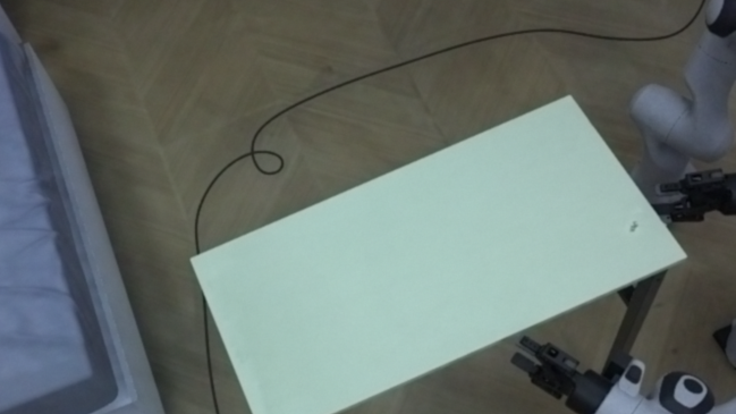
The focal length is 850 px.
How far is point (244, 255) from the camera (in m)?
1.595
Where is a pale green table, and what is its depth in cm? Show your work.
Position in the image: (440, 288)
Edges: (245, 394), (640, 191)
Size in the image = √((640 − 245)² + (394 − 191)²) = 444 px
Real size ≈ 79.4 cm
Depth = focal length × real size / size in the image = 850 × 79.4 / 444 = 152.0 cm
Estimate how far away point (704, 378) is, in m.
2.142
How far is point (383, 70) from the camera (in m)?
2.672
